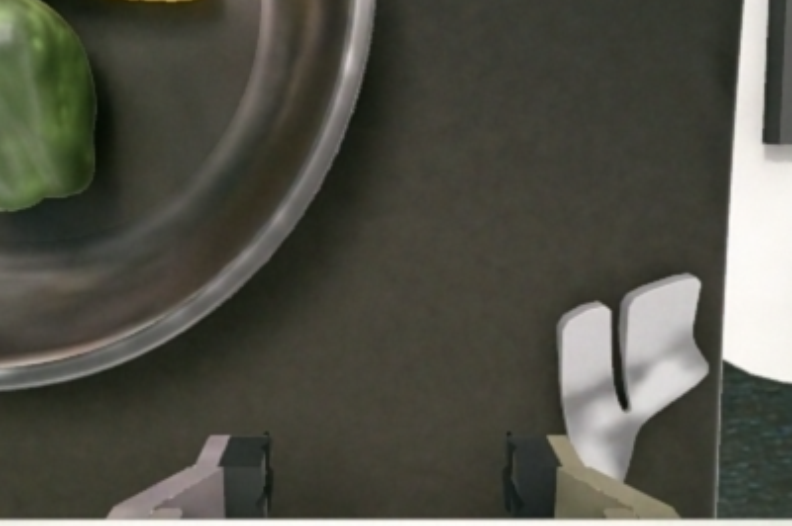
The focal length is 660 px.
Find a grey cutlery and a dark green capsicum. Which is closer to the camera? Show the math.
Grey cutlery: pixel (646, 352), depth ≈ 22.3 cm
Dark green capsicum: pixel (8, 66), depth ≈ 17.2 cm
Depths: 17.2 < 22.3
Closer to the camera: dark green capsicum
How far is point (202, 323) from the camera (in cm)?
23.0
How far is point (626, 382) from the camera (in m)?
0.23
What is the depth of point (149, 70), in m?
0.21
